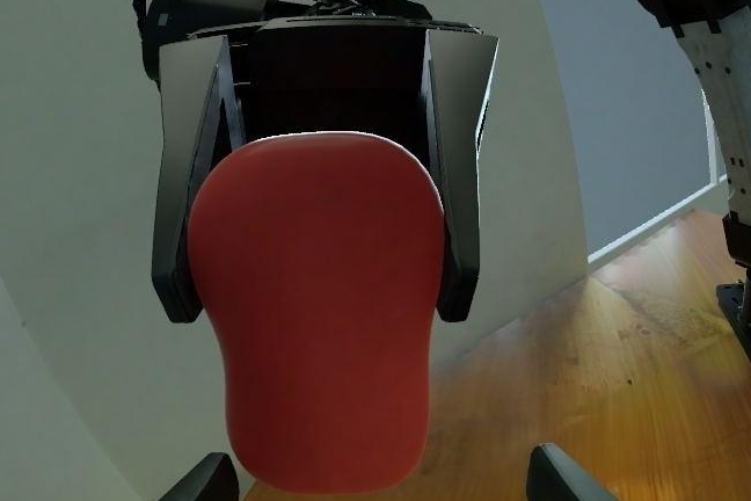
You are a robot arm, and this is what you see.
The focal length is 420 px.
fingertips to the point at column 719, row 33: 36 cm.
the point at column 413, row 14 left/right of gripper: Right.
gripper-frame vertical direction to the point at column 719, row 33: Up.
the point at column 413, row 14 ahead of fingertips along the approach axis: 17 cm.
